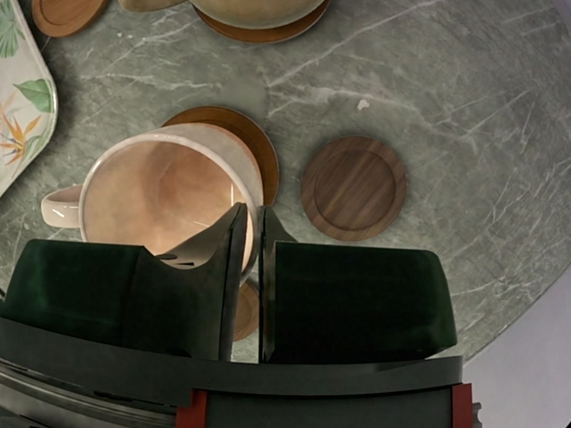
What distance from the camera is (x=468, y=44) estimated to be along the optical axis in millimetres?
217

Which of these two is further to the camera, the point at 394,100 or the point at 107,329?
the point at 394,100

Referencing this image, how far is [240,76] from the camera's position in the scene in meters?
0.228

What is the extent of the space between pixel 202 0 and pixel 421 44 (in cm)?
17.7

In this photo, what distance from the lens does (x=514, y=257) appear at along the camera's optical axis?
291 mm

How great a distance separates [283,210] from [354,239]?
0.066 meters

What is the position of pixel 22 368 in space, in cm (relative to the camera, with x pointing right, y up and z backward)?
(-4.1, -2.4, -3.3)

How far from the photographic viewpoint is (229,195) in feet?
0.701

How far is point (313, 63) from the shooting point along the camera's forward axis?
225mm

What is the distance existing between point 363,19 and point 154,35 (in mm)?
167

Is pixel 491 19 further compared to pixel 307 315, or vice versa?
pixel 491 19

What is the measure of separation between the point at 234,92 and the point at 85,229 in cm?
15.4

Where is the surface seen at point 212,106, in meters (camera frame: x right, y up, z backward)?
(-0.055, 0.082, -0.225)

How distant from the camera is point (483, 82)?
228 mm

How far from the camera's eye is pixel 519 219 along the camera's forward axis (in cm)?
27.5

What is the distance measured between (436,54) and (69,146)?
1.091 feet

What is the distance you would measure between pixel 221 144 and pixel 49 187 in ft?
0.768

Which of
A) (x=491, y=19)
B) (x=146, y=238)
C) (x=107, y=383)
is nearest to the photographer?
(x=107, y=383)

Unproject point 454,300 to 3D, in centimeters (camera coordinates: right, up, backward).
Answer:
(18.7, -9.3, -30.6)

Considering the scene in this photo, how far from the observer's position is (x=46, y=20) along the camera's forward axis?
18.9 cm

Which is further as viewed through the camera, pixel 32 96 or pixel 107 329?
pixel 32 96

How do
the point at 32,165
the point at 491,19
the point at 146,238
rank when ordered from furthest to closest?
the point at 32,165 > the point at 491,19 > the point at 146,238

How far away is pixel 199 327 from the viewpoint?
0.066 metres
